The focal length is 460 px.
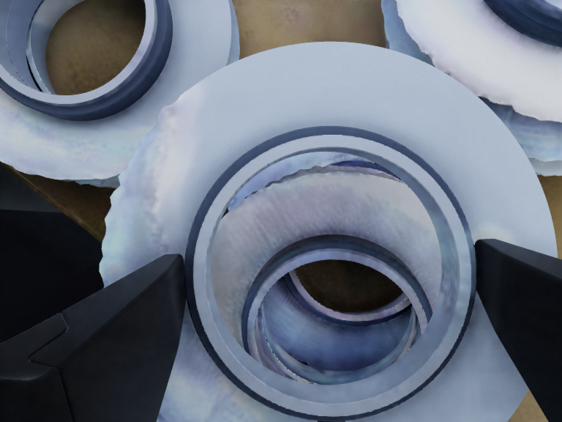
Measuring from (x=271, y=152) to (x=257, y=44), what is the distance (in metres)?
0.12

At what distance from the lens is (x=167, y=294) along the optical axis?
3.62 inches

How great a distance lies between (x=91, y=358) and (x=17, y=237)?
56.7 centimetres

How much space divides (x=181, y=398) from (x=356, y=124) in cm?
8.0

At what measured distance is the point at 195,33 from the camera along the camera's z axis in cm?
16.9

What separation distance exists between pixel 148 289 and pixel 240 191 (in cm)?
11.3

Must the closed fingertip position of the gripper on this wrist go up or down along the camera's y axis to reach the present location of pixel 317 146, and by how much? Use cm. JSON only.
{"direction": "up", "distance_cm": 2.8}

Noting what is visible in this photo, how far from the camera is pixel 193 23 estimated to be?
16.9 centimetres

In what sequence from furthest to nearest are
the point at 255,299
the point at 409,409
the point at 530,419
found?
the point at 530,419 > the point at 255,299 > the point at 409,409

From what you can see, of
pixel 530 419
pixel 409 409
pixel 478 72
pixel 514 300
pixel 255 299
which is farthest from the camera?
pixel 530 419

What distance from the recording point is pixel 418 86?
11.2 centimetres

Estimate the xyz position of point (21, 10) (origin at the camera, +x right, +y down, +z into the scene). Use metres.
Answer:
(-0.101, -0.078, 0.179)

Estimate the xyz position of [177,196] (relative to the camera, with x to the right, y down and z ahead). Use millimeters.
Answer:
(-26, -4, 113)

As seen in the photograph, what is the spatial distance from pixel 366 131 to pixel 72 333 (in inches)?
2.86

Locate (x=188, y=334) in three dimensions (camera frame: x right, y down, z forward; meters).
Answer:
(-0.023, 0.030, 0.113)

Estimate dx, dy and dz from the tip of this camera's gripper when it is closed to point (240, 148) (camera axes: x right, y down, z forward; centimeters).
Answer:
(-2.1, -2.9, 0.5)

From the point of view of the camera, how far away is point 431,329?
0.365ft

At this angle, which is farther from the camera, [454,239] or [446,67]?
[446,67]

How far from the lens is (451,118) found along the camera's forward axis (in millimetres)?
112

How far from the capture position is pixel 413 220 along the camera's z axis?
158 millimetres

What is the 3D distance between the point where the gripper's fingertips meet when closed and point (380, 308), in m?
0.09

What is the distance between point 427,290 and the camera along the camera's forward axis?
162 mm

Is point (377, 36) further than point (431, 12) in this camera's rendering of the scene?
Yes

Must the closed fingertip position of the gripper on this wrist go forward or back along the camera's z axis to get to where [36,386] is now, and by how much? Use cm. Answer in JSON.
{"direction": "back", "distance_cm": 5.6}

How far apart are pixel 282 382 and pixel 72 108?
117 millimetres

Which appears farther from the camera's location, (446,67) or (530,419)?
(530,419)

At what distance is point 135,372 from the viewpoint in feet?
0.25
